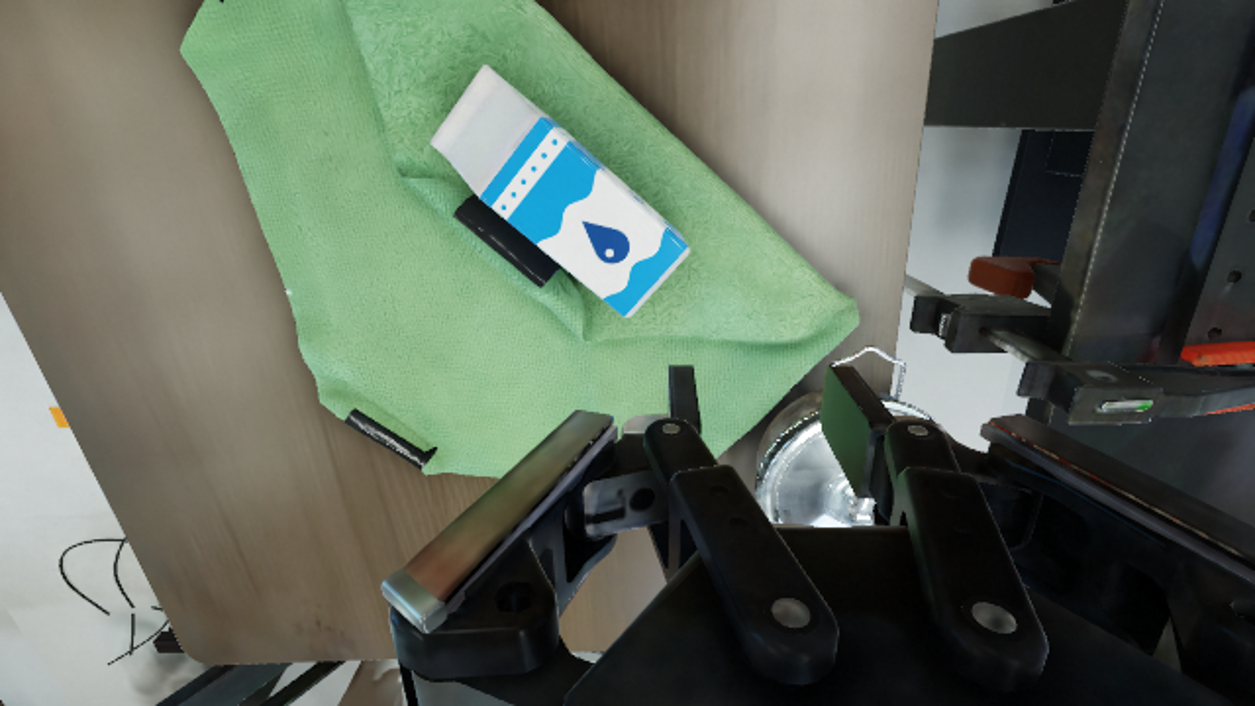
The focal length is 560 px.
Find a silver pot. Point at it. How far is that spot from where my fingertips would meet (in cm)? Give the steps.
Where the fingertips would meet: pixel (756, 390), depth ≈ 17.2 cm
Silver pot: pixel (799, 408), depth ≈ 28.4 cm
Ahead = object depth − fingertip depth = 28.4 − 17.2 = 11.2 cm
Right of the fingertips ≈ 4.7 cm
Down from the fingertips ≈ 1.7 cm
Total distance = √(ahead² + right² + down²) = √(11.2² + 4.7² + 1.7²) = 12.3 cm
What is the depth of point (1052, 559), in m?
0.12
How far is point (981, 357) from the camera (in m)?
1.06
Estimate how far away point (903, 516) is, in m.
0.10
